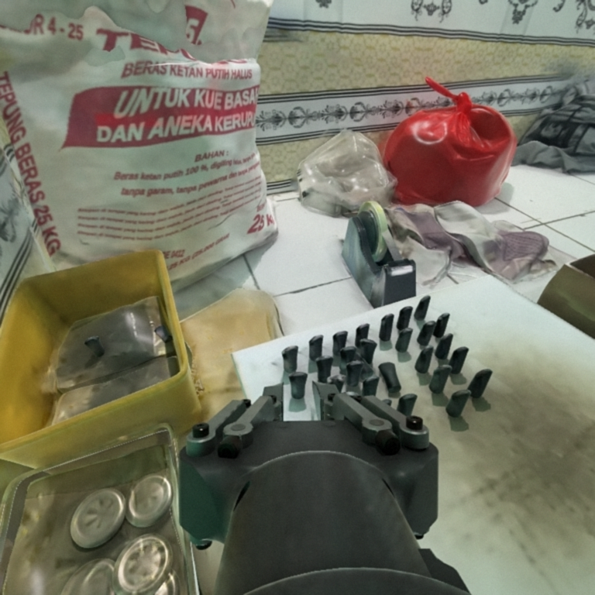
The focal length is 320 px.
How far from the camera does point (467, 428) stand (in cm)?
22.2

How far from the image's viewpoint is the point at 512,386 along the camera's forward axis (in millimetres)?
248

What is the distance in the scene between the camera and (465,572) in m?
0.164

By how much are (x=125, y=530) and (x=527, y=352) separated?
0.357 m

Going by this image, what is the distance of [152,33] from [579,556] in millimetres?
524

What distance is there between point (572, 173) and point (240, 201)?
0.963 metres

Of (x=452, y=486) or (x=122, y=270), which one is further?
(x=122, y=270)

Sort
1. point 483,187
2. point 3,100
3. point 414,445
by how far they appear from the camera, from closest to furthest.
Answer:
1. point 414,445
2. point 3,100
3. point 483,187

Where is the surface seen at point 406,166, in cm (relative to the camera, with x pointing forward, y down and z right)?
(68.1, -28.2, 23.4)

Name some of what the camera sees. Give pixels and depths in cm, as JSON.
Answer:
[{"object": "small dark cylinder", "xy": [300, 380], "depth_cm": 22.6}, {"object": "red plastic bag", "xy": [436, 161], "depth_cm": 65.2}, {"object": "round disc", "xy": [93, 521], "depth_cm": 23.9}]

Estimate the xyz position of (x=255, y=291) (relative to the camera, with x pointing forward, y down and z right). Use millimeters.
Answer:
(490, -9, -65)

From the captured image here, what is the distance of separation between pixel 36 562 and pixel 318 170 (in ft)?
2.325

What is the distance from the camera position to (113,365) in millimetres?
338

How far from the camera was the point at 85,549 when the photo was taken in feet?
0.760

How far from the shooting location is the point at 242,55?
0.437 metres

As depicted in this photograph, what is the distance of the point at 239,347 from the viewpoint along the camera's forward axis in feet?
1.267

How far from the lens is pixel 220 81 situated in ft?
1.200

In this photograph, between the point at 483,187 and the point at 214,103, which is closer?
the point at 214,103
